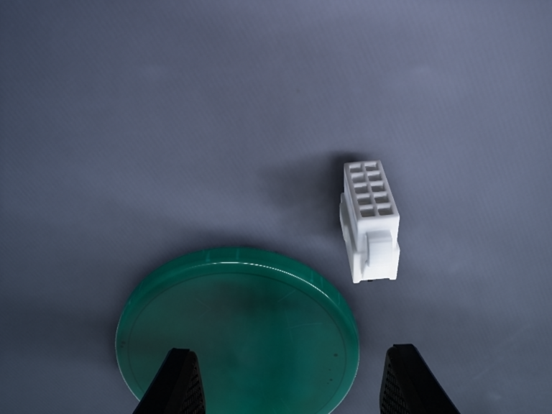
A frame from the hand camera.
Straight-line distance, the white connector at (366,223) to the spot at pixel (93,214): 86 mm.
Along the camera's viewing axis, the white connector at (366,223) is 98 mm out.
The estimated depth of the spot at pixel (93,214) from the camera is 131 mm.
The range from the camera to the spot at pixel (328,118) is 117 mm.
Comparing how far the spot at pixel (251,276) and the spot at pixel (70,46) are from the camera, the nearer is the spot at pixel (70,46).
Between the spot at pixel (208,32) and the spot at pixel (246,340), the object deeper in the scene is the spot at pixel (246,340).
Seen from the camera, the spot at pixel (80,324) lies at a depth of 151 mm.
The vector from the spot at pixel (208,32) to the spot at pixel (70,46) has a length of 37 mm.
